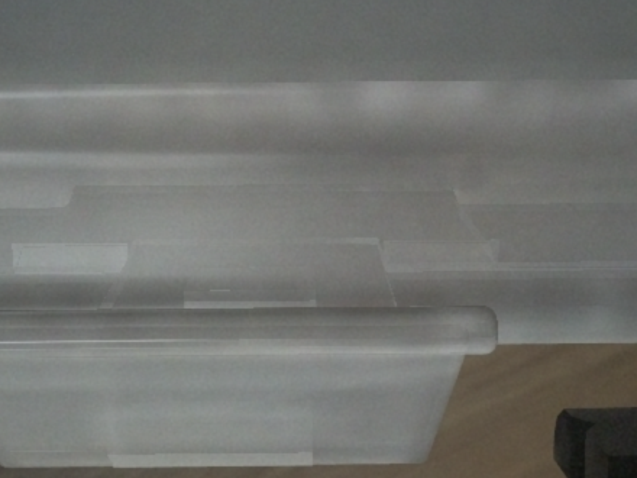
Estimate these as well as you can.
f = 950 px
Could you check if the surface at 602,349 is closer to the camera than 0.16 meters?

no

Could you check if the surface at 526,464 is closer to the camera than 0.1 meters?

no

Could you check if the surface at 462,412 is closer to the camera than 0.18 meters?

no

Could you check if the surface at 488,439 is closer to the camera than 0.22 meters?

no

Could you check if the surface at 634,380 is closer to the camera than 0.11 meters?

no

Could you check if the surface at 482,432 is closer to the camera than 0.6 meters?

yes

